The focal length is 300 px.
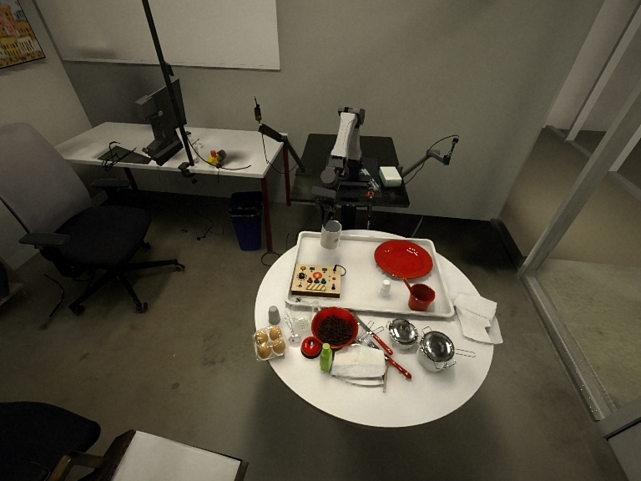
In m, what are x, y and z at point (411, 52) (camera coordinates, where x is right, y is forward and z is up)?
(0.642, 2.095, 1.333)

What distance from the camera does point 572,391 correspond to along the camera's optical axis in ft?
5.374

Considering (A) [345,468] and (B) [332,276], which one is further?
(A) [345,468]

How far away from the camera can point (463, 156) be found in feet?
8.232

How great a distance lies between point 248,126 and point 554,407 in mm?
2858

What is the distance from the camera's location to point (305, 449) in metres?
1.412

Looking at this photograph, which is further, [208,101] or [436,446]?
[208,101]

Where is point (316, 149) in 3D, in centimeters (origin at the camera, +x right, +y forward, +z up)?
(-2.5, 195.1, 60.3)

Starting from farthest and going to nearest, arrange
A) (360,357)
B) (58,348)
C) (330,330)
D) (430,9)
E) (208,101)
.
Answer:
(208,101), (430,9), (58,348), (330,330), (360,357)

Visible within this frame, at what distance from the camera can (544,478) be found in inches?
52.79

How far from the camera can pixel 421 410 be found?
870 millimetres

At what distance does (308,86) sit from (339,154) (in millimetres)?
1449

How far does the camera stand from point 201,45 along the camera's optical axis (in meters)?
2.243

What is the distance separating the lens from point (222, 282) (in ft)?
7.264

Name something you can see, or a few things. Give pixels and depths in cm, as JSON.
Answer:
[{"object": "white folded cloth", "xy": [471, 307], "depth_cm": 112.7}, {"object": "blue bin", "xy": [246, 203], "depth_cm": 235.2}, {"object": "white tea towel", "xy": [359, 358], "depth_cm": 96.2}, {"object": "wooden button board", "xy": [305, 282], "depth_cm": 120.0}, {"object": "desk chair", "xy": [114, 240], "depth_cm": 186.8}, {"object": "mug", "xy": [332, 235], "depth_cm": 120.7}]

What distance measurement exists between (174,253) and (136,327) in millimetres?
710

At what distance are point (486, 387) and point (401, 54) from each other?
2221 mm

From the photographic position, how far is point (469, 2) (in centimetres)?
188.7
